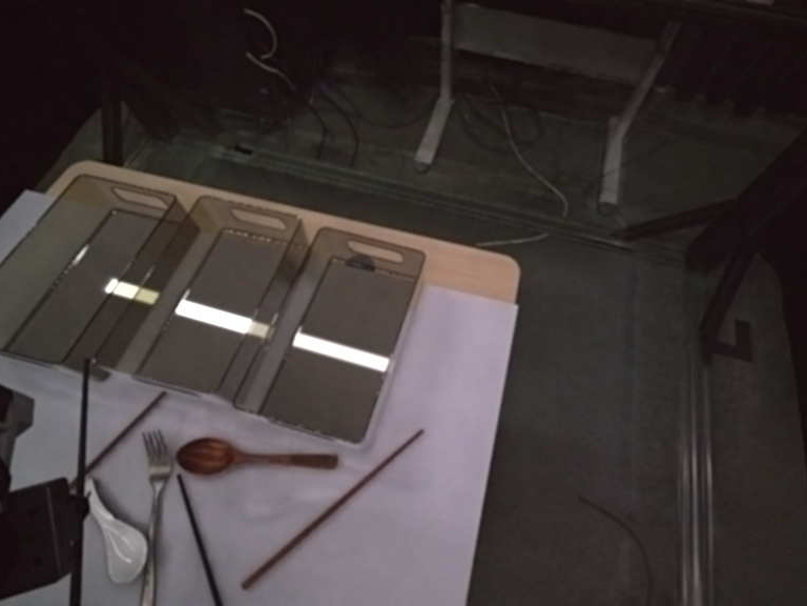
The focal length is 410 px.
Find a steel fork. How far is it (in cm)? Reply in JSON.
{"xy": [157, 480], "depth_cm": 47.5}
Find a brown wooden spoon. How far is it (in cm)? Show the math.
Pixel: (215, 455)
Edge pixels: (175, 456), (338, 456)
Size in the image = 338 - 175 = 163 px
Actual size ≈ 18.8 cm
Depth = focal length · actual size / size in the image = 410 · 18.8 / 163 = 47.3 cm
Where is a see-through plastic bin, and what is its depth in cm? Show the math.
Pixel: (353, 354)
Edge pixels: (298, 433), (363, 235)
Size in the image = √((363 - 298)² + (433 - 235)²) = 208 px
Actual size ≈ 26.9 cm
Depth = focal length · actual size / size in the image = 410 · 26.9 / 208 = 53.0 cm
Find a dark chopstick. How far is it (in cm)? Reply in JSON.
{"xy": [84, 406], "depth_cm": 39.3}
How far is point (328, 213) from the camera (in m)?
1.45
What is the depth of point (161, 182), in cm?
70.0
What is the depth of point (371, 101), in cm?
171.3
